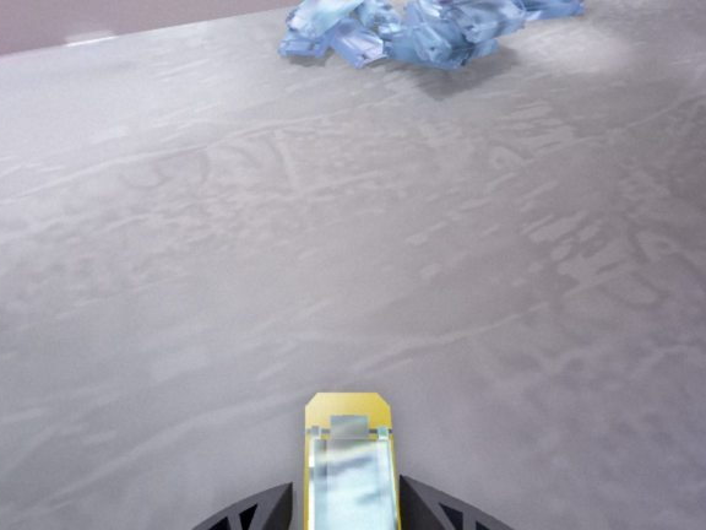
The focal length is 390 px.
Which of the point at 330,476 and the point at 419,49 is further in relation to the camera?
the point at 419,49

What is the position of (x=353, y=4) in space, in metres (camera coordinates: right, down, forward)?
(-0.001, -0.155, 0.231)

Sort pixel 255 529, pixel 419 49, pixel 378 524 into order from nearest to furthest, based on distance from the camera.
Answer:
1. pixel 255 529
2. pixel 378 524
3. pixel 419 49

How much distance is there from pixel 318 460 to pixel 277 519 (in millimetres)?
20

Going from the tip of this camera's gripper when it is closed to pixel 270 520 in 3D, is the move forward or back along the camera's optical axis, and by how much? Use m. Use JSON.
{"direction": "back", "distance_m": 0.026}

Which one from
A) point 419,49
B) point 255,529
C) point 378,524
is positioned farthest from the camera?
point 419,49

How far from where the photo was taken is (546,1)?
27.3 centimetres

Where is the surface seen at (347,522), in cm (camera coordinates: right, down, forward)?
(-0.2, 7.1, 10.8)

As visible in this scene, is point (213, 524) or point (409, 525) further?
point (409, 525)

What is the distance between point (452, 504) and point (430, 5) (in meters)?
0.26

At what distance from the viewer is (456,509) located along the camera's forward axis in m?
0.10

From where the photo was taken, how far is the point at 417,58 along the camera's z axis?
0.760 ft

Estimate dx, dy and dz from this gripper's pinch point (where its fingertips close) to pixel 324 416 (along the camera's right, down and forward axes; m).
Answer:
(-0.007, -0.021, 0.008)

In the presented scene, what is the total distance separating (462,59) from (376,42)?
5.3cm

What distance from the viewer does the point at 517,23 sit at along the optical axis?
0.732ft

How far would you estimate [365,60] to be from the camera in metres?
0.24

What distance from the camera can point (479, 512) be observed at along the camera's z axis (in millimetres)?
100

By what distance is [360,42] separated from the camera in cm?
23.8

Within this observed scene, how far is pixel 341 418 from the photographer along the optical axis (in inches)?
4.82

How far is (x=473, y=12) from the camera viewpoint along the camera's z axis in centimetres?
20.9

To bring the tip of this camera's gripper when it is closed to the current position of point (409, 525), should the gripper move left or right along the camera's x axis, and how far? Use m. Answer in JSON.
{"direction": "right", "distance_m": 0.019}

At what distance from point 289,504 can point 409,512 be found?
0.114 feet

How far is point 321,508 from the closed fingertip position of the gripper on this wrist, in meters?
0.01

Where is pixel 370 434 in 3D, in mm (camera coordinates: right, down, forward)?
(5, 54, 125)

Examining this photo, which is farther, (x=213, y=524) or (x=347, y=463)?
(x=347, y=463)

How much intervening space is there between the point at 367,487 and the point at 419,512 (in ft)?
0.05
